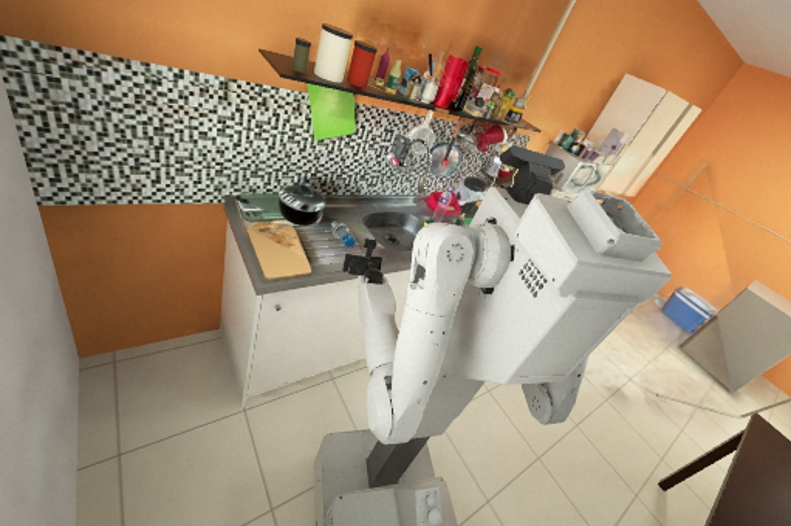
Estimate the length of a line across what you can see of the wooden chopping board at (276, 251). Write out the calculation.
Physical size ≈ 20.4 cm
Endpoints: (256, 259), (301, 243)
Size in the image = √((301 - 256)² + (259 - 243)²) = 48 px
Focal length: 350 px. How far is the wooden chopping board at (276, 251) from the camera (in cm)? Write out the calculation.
Depth = focal length × physical size / size in the image = 350 × 20.4 / 48 = 148.7 cm
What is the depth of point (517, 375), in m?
0.747
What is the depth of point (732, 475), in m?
1.509
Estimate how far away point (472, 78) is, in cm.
158.9
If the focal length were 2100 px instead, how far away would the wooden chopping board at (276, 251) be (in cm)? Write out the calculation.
Depth = focal length × physical size / size in the image = 2100 × 20.4 / 48 = 892.5 cm
